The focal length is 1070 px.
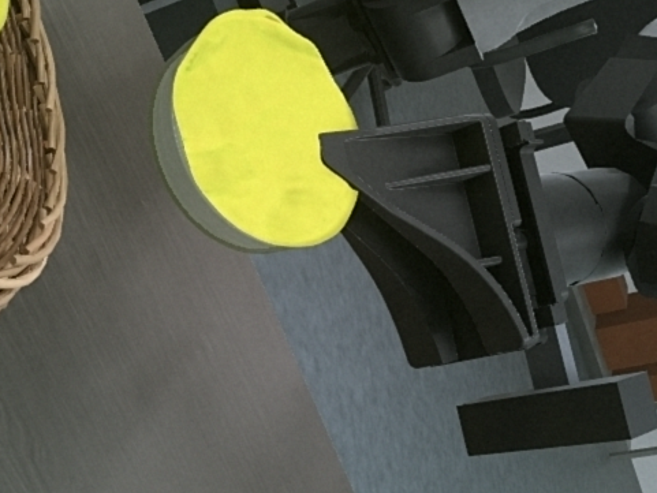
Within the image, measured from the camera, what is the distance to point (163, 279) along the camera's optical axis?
2.028ft

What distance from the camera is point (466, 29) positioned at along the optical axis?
779 mm

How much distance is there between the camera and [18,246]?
1.305 feet

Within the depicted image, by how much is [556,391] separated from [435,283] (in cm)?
7.2

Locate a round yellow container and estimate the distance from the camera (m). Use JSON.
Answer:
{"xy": [256, 74], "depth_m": 0.405}

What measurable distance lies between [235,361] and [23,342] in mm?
197

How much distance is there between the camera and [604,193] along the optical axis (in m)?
0.520

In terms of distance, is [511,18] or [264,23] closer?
[264,23]

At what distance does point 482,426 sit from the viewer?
51.1 cm

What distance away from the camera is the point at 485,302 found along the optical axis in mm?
445

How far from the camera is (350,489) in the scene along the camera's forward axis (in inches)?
30.71

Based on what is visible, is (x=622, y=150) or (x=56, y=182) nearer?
(x=56, y=182)

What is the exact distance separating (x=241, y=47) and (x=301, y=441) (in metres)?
0.386

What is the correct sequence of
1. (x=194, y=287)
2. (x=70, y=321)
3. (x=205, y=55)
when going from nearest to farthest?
(x=205, y=55), (x=70, y=321), (x=194, y=287)

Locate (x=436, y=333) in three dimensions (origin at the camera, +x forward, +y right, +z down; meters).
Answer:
(0.473, 0.047, 0.038)

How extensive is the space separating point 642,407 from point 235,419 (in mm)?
272

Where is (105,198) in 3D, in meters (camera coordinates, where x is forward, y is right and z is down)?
(0.585, -0.122, -0.026)

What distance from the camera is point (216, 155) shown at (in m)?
0.381
